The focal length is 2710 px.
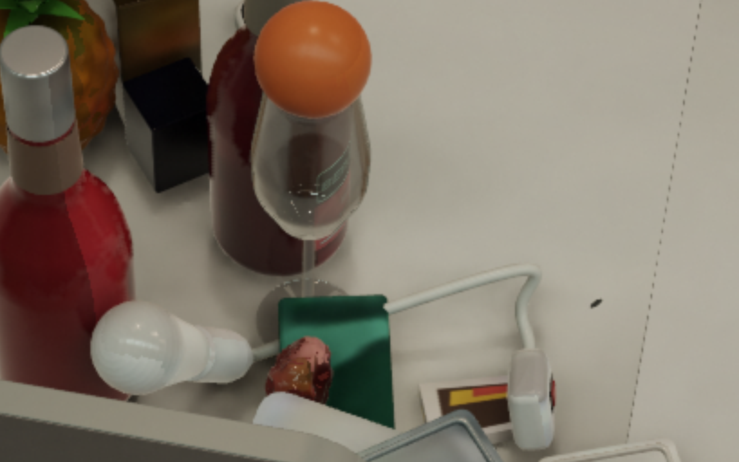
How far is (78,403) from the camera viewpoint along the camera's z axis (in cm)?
111.7

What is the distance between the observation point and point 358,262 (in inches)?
62.47

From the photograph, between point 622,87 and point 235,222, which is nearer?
point 235,222

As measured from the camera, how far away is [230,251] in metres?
1.568

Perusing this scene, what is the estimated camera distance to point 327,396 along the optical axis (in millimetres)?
1477

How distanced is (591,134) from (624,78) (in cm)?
5.0

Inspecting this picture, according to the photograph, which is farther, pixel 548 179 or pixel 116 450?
pixel 548 179

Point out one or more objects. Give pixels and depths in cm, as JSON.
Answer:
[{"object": "orange", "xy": [302, 64], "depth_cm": 134.3}]

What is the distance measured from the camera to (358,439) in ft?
4.652

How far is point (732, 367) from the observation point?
1.548 metres

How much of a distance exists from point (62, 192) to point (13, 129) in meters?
0.051

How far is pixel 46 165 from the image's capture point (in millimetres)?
1351

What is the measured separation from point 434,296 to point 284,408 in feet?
0.444

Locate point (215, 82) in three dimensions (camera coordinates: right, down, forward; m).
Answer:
(-0.084, -0.081, 1.477)

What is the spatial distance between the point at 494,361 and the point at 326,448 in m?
0.447

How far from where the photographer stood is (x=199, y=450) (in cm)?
110.7

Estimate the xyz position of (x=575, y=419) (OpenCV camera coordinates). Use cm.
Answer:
(11.6, 10.6, 152.5)

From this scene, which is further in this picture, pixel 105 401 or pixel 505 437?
pixel 505 437
